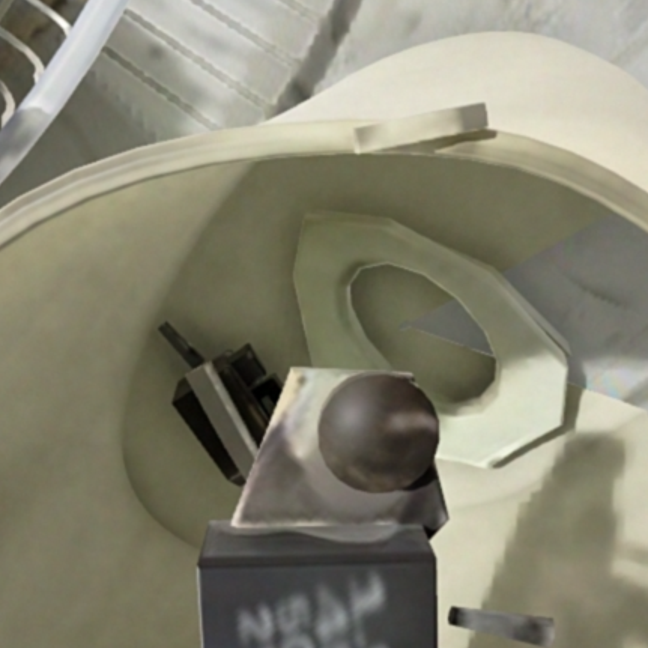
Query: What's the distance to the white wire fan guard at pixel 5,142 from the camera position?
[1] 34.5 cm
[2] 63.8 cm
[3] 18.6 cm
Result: 3
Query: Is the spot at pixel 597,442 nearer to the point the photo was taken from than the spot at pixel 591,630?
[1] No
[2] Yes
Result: 1
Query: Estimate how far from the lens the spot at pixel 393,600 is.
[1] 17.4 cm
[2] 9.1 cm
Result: 2
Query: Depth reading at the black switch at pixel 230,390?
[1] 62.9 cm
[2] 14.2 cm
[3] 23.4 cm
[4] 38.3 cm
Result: 3
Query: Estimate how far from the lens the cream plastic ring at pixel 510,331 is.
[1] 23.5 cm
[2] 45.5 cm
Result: 1
